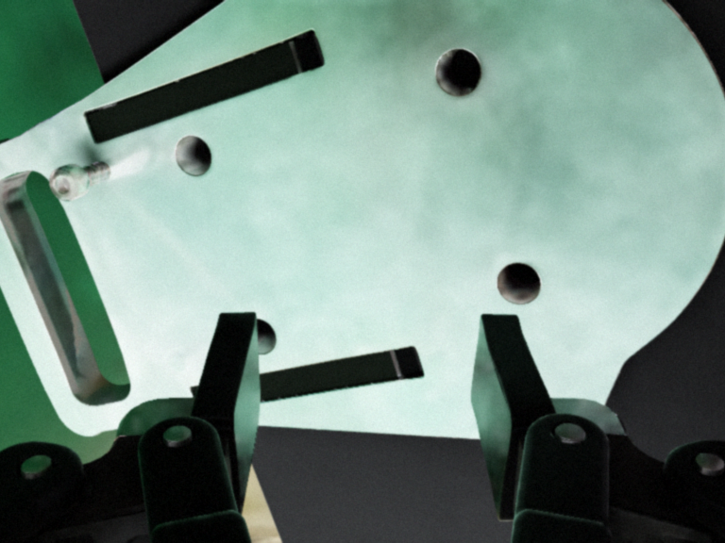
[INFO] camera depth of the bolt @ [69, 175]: 0.290 m
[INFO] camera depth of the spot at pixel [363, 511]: 0.350 m
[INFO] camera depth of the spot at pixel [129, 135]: 0.305 m
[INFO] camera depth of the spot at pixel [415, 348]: 0.295 m
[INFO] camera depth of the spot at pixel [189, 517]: 0.108 m
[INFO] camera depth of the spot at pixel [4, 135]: 0.397 m
